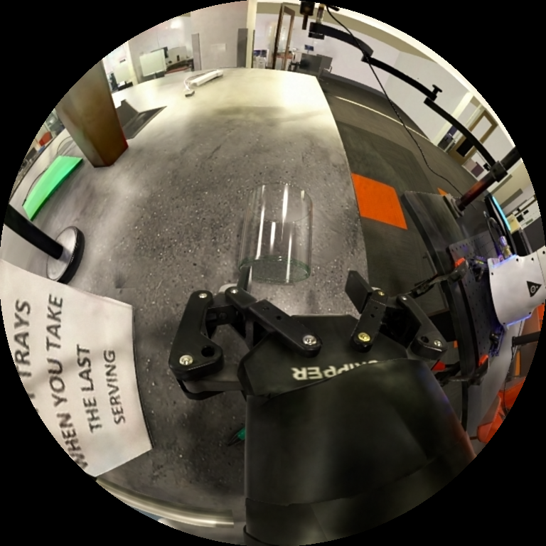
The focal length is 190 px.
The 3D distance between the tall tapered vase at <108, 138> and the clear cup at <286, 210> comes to 45.9 cm.
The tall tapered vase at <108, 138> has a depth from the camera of 22.9 cm.
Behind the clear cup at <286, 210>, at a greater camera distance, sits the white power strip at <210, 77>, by 32.6 cm.
